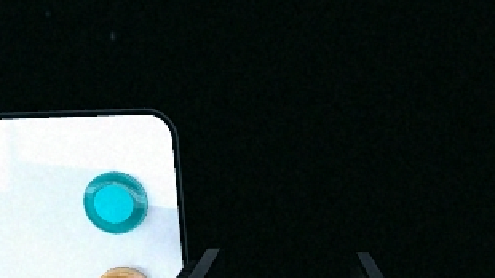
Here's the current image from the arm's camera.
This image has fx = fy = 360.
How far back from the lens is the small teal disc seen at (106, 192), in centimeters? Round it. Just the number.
17
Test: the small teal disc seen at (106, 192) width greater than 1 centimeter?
yes
